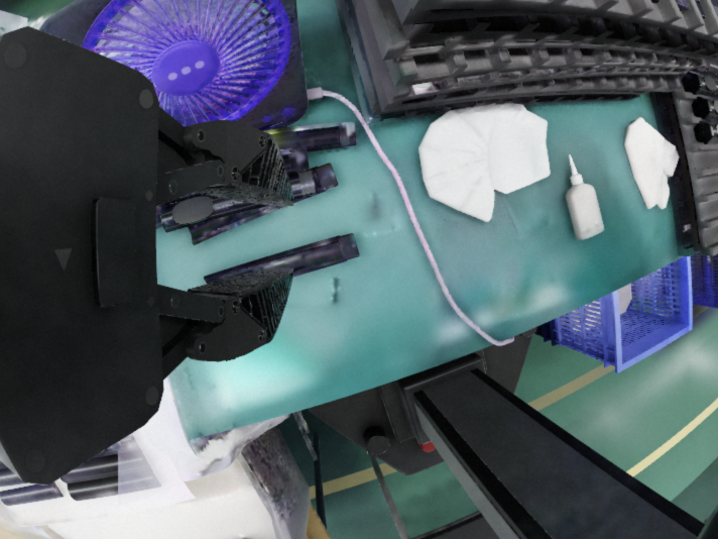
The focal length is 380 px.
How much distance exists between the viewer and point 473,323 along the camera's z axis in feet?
1.11

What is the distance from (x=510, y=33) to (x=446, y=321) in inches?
9.68

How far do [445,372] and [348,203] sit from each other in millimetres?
507

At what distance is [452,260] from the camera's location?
0.34 meters

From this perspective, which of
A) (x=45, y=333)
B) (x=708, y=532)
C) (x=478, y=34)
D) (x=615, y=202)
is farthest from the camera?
(x=615, y=202)

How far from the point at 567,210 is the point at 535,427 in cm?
31.2

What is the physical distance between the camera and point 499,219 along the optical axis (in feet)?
1.11

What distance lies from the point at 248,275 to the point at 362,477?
1161 mm

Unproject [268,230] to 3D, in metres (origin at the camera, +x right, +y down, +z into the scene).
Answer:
(-0.076, -0.032, 0.312)

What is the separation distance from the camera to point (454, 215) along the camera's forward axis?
0.33 metres

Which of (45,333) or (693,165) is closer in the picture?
(45,333)

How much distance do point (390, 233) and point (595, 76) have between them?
0.771 feet

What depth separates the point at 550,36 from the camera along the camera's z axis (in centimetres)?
18.0

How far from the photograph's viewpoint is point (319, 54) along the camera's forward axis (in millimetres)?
305

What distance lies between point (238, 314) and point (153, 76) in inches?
6.66

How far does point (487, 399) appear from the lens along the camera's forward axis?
591 millimetres

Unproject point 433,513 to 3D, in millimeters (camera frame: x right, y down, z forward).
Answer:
(244, 890, 1176)

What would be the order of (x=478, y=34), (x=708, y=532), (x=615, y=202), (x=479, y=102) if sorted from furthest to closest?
(x=615, y=202)
(x=479, y=102)
(x=478, y=34)
(x=708, y=532)

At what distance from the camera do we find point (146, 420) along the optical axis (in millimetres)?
75

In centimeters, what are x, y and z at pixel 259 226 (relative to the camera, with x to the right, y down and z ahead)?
(-8.3, -3.6, 31.1)

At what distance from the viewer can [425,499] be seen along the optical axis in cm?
116.5

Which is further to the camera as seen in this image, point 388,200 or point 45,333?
point 388,200

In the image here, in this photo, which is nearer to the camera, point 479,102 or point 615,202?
point 479,102
